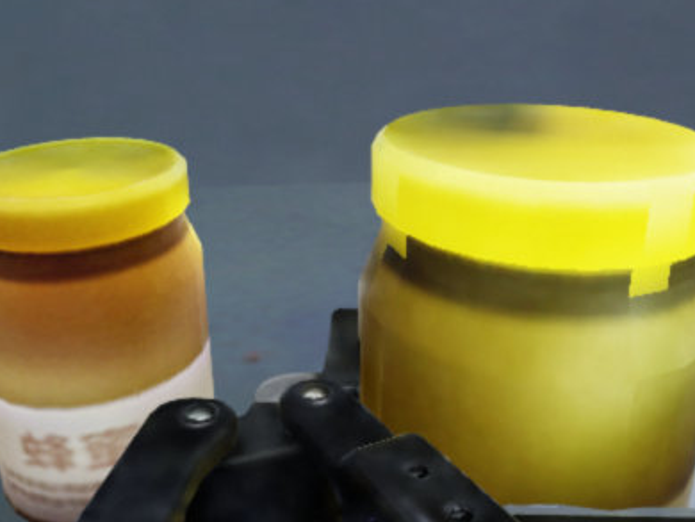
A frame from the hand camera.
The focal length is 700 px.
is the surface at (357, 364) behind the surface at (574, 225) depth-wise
Yes.

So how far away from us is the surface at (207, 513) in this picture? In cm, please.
Depth: 11.2 cm.

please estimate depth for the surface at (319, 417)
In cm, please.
Somewhere near 11.0 cm.

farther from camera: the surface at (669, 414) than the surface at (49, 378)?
No.

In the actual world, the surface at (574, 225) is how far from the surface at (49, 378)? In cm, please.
Around 15.0 cm, point to point.

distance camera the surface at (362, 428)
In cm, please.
I'd estimate 10.8 cm.

